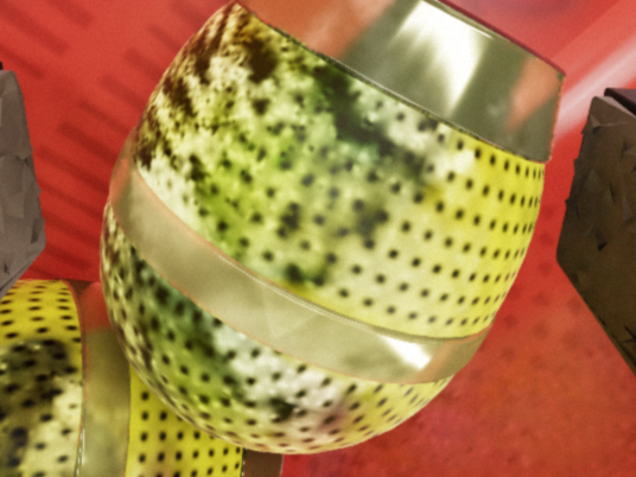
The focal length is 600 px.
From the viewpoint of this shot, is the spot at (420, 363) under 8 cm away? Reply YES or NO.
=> YES
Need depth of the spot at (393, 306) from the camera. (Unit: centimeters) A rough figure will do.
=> 6 cm
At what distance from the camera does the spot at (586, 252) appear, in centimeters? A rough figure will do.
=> 8 cm
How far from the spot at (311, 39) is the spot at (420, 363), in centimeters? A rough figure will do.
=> 4 cm
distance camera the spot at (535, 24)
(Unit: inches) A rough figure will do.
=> 4 in
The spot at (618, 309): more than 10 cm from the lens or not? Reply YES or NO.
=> NO
